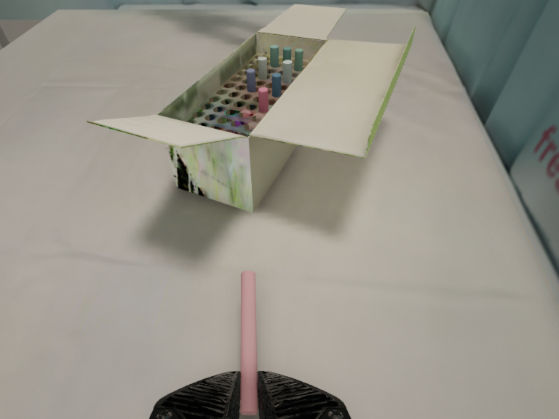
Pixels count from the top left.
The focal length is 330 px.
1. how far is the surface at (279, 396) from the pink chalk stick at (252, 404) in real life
3.4cm
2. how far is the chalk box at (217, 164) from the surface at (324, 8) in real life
24.4cm
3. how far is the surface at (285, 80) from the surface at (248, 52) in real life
6.7cm
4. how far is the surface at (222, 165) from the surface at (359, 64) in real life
14.4cm
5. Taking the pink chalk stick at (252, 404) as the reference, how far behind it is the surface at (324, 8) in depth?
22.5cm
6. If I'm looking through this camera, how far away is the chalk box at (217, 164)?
24.8cm
